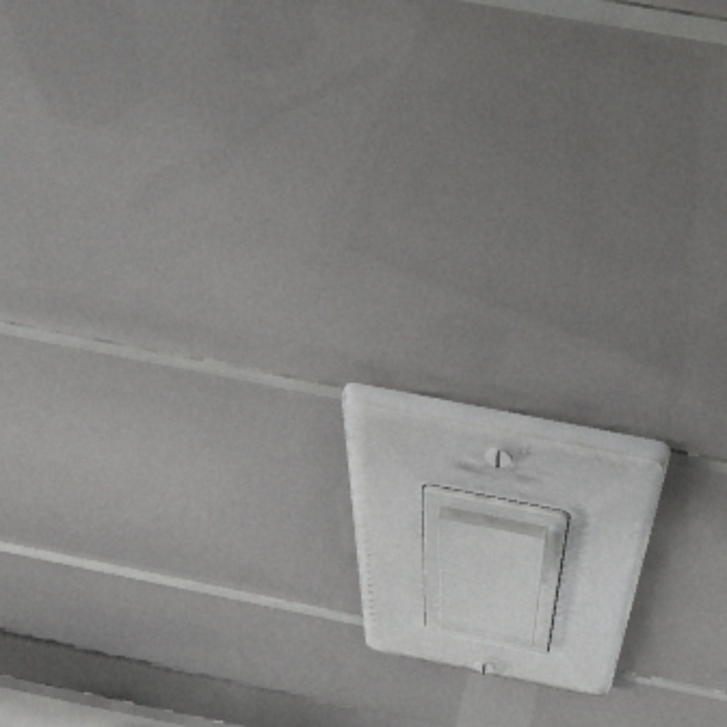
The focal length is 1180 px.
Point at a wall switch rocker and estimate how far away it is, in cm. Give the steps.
Location: (494, 559)
Opposite edges: (439, 570), (540, 583)
Size in pixels = sqrt((540 - 439)^2 + (583 - 570)^2) = 102 px
True size ≈ 2.5 cm
Distance = focal length * true size / size in pixels = 1180 * 2.5 / 102 = 28.9 cm
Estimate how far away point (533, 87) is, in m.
0.187
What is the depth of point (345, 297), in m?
0.233
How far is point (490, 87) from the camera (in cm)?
18.9
